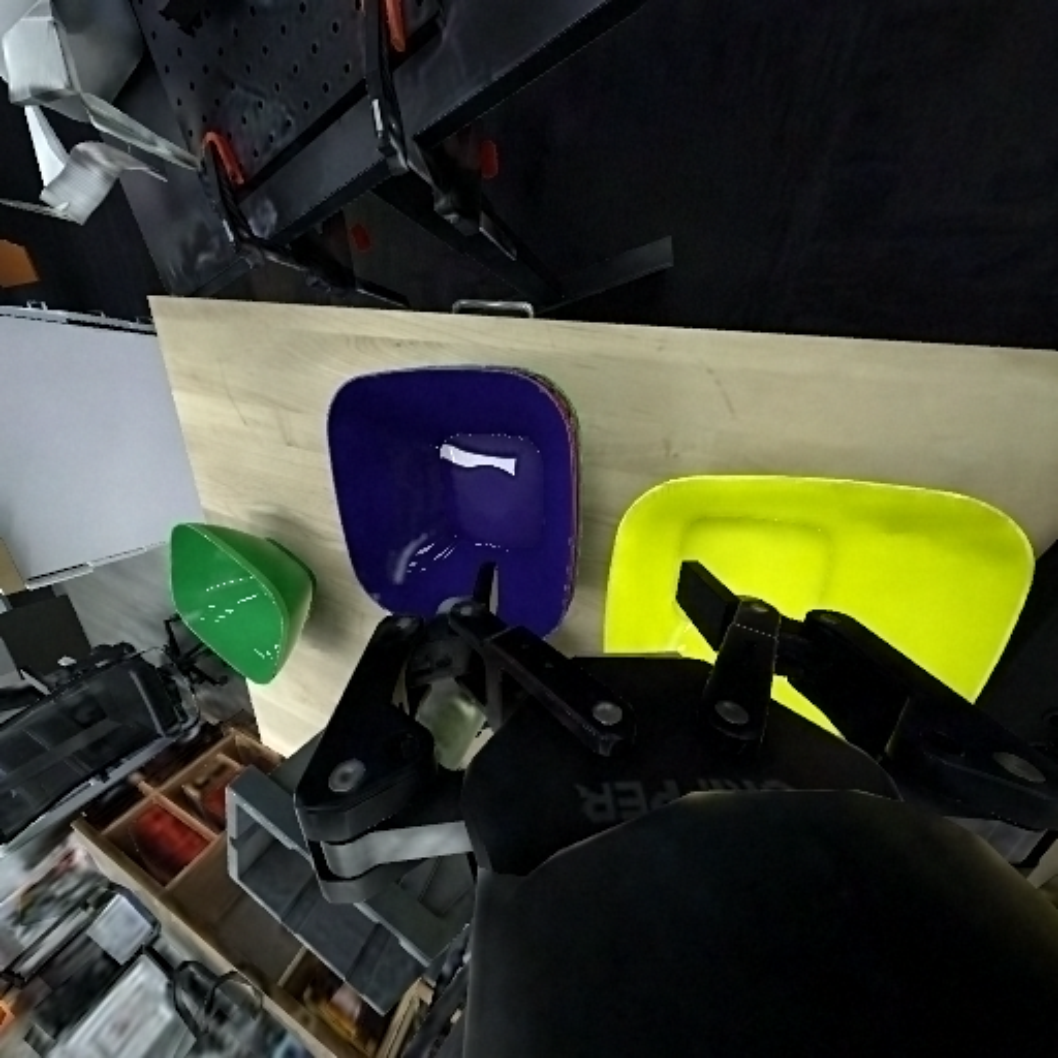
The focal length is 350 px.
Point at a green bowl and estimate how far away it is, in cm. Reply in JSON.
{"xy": [230, 585], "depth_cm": 52.4}
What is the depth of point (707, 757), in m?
0.068
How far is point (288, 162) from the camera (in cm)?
33.7
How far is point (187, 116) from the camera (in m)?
0.349
